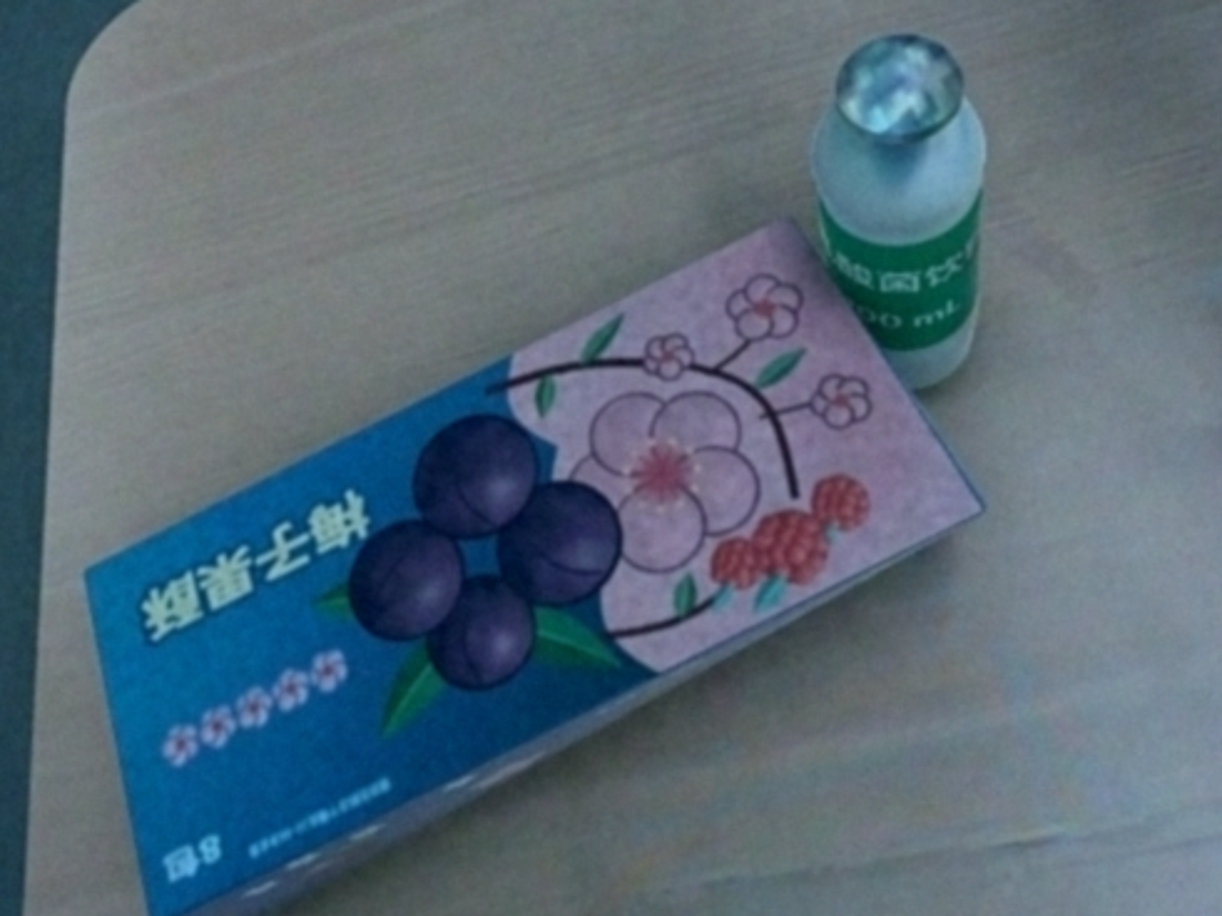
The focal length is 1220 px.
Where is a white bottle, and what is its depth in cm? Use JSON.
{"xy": [884, 220], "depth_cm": 26.5}
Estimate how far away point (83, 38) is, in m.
1.57
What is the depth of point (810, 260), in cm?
31.0
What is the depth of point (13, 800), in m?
1.11
